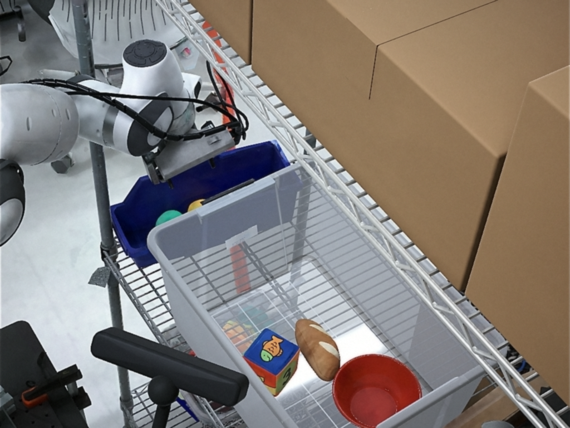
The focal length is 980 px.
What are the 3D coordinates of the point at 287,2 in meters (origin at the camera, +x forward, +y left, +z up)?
(1.001, -0.003, 0.215)

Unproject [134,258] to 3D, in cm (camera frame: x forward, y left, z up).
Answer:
(194.1, 29.7, -8.9)

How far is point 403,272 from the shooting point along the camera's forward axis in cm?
97.2

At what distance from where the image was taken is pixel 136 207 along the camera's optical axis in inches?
78.84

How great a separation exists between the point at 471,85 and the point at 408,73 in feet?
0.184

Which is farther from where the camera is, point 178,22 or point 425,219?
point 178,22

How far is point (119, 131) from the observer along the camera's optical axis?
4.971 ft

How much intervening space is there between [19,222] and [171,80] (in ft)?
1.381

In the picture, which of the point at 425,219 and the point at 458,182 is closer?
the point at 458,182

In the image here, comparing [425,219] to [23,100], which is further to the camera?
[23,100]

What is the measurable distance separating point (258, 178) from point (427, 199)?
1.200 m

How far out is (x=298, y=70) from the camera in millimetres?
1036

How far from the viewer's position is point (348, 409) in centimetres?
176.9

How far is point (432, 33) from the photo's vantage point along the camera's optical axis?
2.967 feet

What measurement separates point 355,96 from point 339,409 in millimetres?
885

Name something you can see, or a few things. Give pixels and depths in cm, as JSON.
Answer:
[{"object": "brown bread loaf", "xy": [327, 367], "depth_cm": 177.9}]

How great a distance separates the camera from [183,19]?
1.207 meters

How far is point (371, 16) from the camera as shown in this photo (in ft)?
3.003
